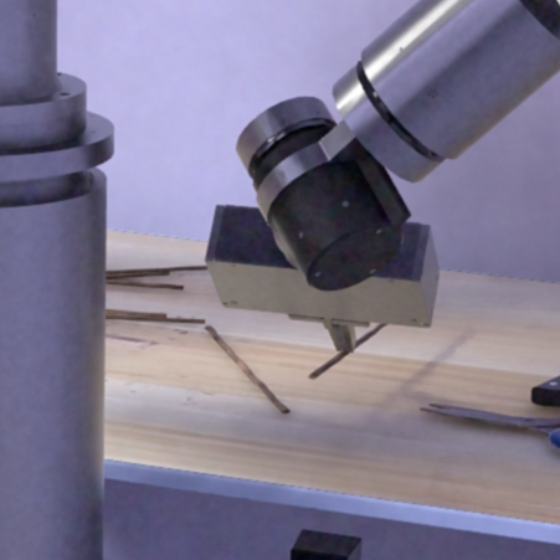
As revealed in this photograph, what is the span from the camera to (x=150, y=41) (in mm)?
2404

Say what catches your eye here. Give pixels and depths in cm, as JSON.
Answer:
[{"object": "long thin wooden stick", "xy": [258, 381], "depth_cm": 199.4}]

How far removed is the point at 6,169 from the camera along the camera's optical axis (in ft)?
4.965

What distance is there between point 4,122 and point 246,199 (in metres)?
0.891

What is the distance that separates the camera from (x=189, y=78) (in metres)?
2.399

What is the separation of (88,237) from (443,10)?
0.247 m

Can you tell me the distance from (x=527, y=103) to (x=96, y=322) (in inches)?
30.97

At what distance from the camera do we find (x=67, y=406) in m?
1.577

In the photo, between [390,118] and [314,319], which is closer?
[390,118]

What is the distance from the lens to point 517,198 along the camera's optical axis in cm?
231.6

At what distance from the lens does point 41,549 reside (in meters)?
1.585

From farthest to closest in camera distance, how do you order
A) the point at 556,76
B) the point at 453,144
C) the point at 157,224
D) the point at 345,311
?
the point at 157,224 → the point at 556,76 → the point at 345,311 → the point at 453,144

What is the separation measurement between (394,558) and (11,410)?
93.0 cm

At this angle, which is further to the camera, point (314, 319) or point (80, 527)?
point (314, 319)

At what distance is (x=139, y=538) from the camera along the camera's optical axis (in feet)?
8.267

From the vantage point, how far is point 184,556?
2508mm

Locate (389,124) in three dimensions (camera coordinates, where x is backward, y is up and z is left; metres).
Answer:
(-1.634, 0.091, -0.064)

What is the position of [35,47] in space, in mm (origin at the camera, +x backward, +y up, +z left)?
(-1545, 129, 136)
